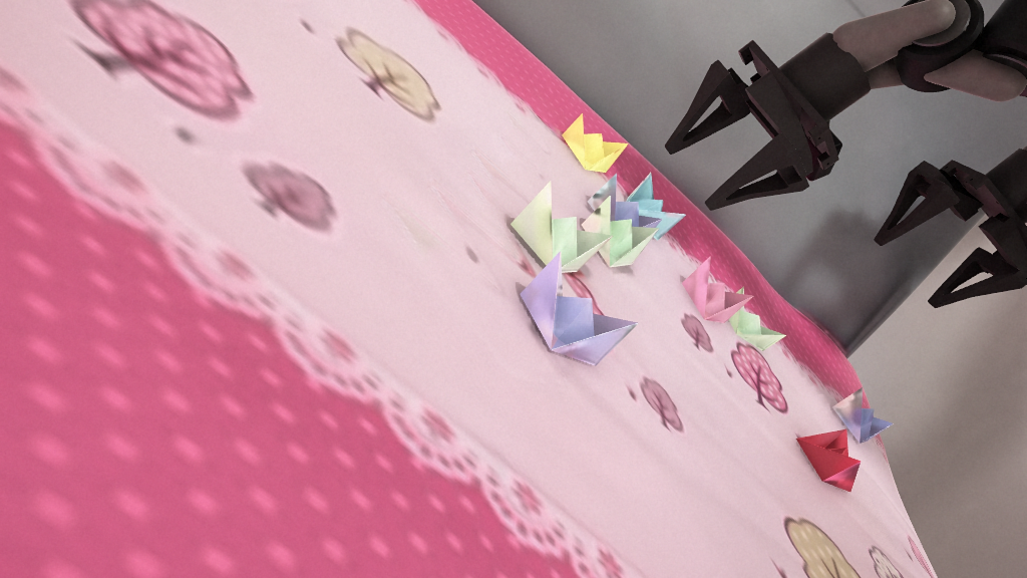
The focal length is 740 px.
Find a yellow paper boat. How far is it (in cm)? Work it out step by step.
Location: (598, 152)
Edges: (569, 127), (613, 161)
Apparent size = √((613 - 569)² + (161 - 127)²) = 56 px
True size ≈ 4.9 cm
Depth = focal length × true size / apparent size = 740 × 4.9 / 56 = 64.8 cm
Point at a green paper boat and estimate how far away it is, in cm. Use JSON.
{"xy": [534, 229], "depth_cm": 40.7}
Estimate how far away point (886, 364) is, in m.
1.076
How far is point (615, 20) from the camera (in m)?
0.738
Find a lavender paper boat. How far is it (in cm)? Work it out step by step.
Location: (601, 332)
Edges: (533, 279), (610, 351)
Apparent size = √((610 - 533)² + (351 - 279)²) = 105 px
True size ≈ 5.2 cm
Depth = focal length × true size / apparent size = 740 × 5.2 / 105 = 36.6 cm
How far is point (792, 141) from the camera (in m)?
0.536
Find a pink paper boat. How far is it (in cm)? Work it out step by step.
Location: (719, 309)
Edges: (694, 271), (734, 313)
Apparent size = √((734 - 694)² + (313 - 271)²) = 58 px
True size ≈ 4.8 cm
Depth = focal length × true size / apparent size = 740 × 4.8 / 58 = 61.2 cm
